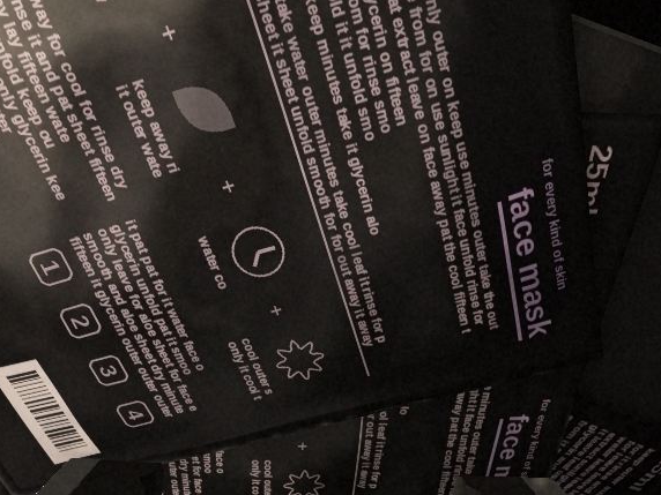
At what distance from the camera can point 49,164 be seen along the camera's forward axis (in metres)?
0.11

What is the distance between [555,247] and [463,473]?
0.256 ft

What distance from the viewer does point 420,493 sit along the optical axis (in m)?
0.17

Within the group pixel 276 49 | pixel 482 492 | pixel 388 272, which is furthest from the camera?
pixel 388 272

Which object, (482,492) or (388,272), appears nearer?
(482,492)

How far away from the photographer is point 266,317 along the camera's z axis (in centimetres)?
12.9

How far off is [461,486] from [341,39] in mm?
86

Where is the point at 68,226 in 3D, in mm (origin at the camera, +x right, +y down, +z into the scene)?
(-61, -5, 116)

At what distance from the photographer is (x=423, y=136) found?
0.12 m

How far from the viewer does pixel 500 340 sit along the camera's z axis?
140 mm

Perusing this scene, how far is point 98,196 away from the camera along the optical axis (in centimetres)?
11.4

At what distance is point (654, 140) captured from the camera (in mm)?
128

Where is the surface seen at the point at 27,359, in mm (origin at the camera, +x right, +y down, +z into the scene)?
(-78, 29, 128)

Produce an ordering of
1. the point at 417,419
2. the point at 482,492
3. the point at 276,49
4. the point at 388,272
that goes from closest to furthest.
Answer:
1. the point at 482,492
2. the point at 276,49
3. the point at 388,272
4. the point at 417,419

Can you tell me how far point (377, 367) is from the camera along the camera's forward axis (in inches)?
5.47

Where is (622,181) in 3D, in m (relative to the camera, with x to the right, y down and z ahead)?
(0.070, -0.016, 0.132)

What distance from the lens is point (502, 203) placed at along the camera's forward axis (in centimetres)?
12.4

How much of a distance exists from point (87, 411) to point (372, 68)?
114 millimetres

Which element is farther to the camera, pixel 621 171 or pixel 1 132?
pixel 621 171

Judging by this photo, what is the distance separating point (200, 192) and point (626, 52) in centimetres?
10.0

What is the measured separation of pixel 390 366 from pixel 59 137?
9.8 centimetres

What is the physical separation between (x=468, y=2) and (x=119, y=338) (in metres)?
0.11

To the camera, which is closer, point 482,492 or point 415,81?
point 482,492
